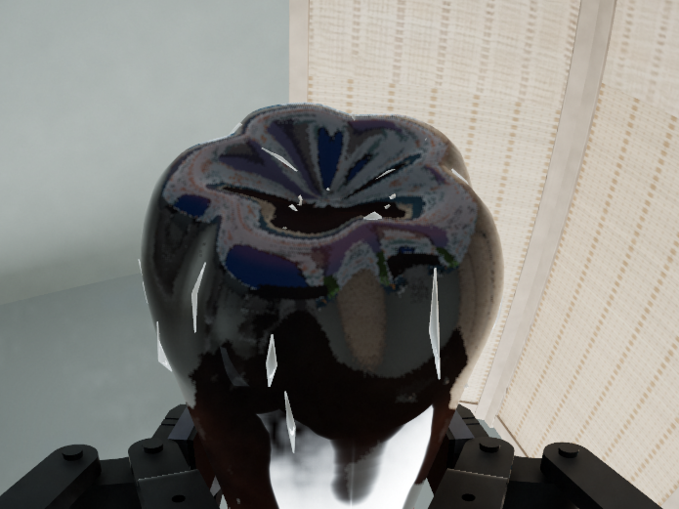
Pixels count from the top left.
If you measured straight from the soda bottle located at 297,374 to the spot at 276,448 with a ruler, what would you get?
2.1 centimeters
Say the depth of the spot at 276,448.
7.4 centimeters
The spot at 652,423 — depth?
61.6 centimeters
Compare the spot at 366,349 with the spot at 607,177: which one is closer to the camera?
The spot at 366,349
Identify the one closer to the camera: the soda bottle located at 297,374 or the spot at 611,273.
The soda bottle located at 297,374
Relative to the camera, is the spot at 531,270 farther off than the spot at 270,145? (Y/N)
Y
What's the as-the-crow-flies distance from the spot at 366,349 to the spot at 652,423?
75.7 centimeters
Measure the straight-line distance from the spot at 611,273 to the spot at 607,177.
14.3 centimeters
